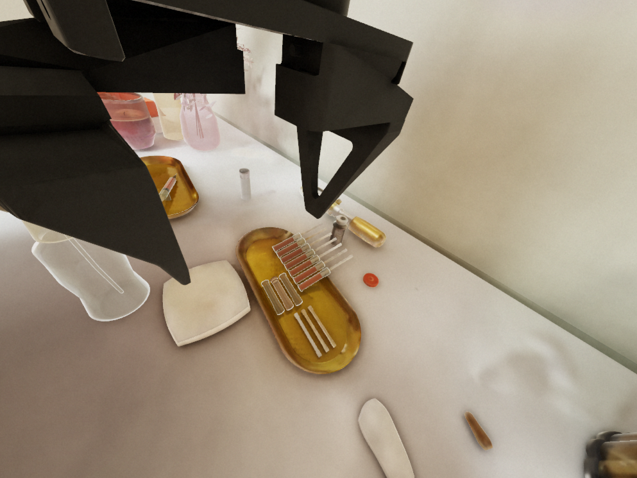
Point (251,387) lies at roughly 18.4 cm from the camera.
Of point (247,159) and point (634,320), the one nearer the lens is point (634,320).
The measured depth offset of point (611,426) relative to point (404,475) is 5.4 cm.
